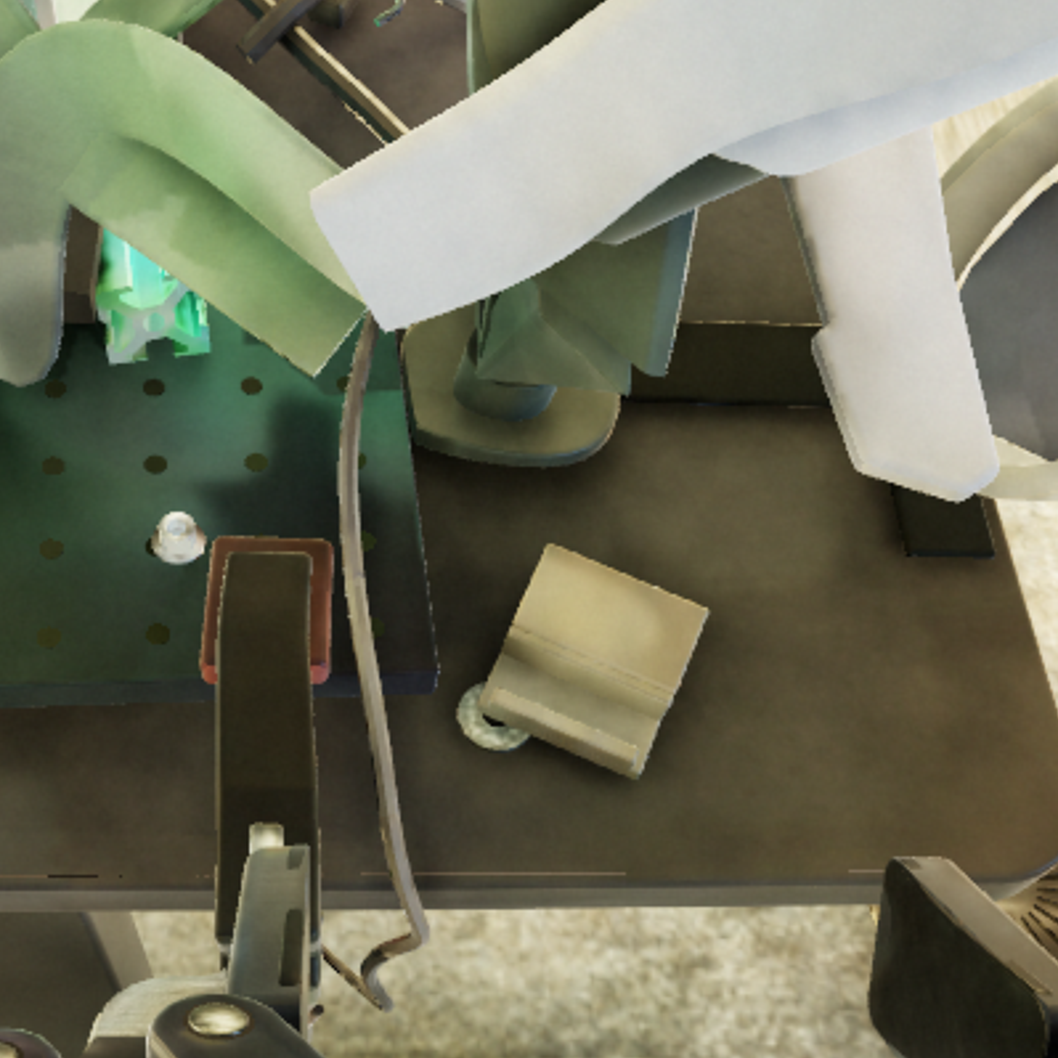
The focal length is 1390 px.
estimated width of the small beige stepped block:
4 cm
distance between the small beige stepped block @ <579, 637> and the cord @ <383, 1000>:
14 cm
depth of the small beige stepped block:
34 cm
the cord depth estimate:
42 cm
